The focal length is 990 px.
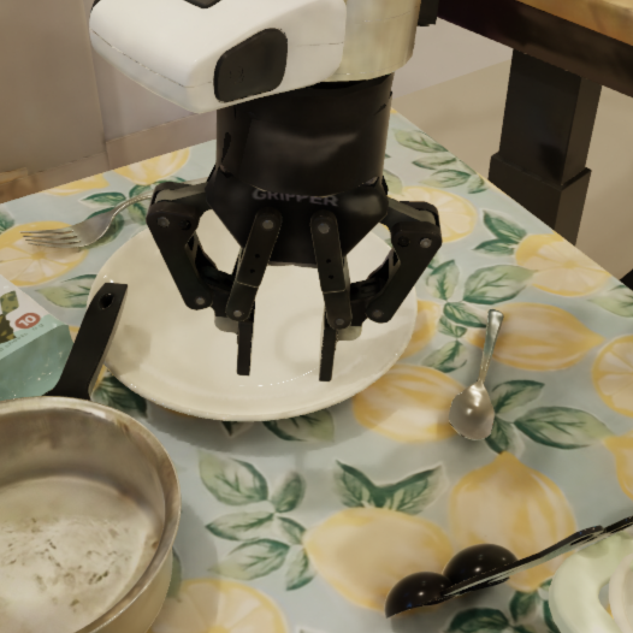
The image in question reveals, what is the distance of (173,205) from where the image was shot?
455 millimetres

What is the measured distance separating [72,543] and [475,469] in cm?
23.6

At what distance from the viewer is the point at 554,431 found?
61.8 cm

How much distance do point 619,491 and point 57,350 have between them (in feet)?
1.164

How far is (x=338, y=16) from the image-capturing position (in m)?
0.359

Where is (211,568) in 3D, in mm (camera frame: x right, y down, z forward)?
(-57, 137, 543)

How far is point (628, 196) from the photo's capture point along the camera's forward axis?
2.101 metres

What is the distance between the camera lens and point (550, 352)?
26.44 inches

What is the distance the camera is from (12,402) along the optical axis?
0.556 meters

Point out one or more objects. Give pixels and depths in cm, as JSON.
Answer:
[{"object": "silver fork", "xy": [88, 232], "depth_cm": 76.0}, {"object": "silver pot", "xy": [86, 542], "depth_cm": 55.1}, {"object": "black measuring spoons", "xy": [480, 568], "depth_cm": 49.7}, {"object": "silver utensil", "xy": [473, 423], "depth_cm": 61.9}]

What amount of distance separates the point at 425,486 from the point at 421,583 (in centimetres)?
9.7

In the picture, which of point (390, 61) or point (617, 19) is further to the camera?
point (617, 19)

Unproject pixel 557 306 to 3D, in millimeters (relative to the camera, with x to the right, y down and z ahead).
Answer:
(173, -7, 706)

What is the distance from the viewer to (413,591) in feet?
1.618

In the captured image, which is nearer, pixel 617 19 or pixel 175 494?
pixel 175 494

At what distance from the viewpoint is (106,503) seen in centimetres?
57.1

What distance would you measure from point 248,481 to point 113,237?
10.28 inches
